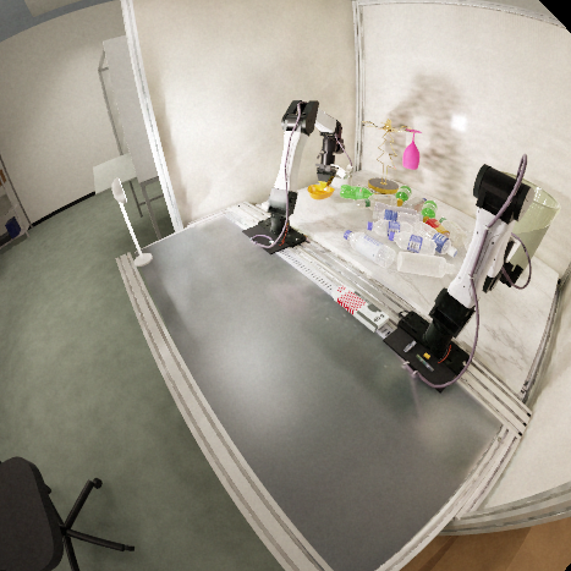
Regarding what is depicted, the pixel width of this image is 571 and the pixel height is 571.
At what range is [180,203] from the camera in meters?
0.985

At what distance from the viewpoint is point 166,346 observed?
614 millimetres

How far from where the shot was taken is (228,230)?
3.241ft

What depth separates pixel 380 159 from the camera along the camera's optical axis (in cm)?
133.9

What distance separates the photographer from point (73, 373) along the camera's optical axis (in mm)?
1385

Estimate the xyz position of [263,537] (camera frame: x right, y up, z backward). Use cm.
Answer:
(-2.5, -40.1, -31.9)

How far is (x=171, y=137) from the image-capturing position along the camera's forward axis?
824mm

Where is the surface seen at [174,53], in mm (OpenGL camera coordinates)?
(-340, 771, -647)

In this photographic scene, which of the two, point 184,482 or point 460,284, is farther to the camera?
point 184,482

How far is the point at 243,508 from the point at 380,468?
0.804 ft

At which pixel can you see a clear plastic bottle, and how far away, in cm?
(358, 243), 82.0 cm

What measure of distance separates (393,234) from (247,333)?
0.567 m

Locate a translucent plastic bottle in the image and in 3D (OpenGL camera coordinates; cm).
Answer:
[417, 263], at (37.5, 6.5, -73.7)

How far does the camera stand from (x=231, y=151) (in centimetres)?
99.8

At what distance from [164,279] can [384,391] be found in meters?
0.679

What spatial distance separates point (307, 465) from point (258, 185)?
3.511 feet

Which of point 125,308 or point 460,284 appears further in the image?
point 125,308

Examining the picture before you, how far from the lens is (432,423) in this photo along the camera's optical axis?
0.453 m
